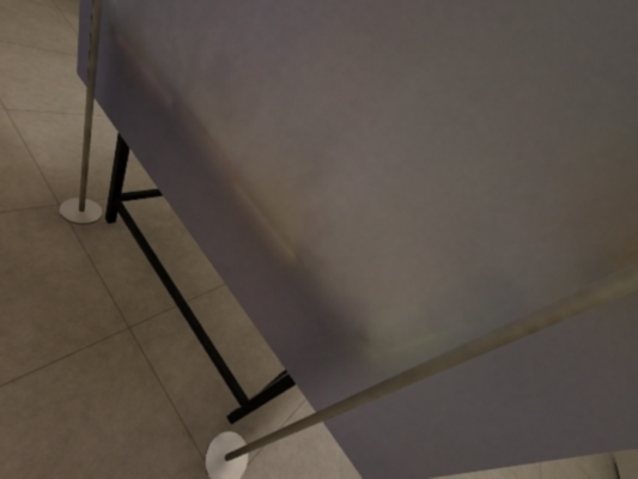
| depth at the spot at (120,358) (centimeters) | 90 |
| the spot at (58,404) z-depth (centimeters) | 75 |
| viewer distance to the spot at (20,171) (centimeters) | 108 |
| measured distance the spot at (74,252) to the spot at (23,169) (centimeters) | 45 |
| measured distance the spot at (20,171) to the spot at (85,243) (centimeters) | 42 |
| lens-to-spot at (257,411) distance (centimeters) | 105 |
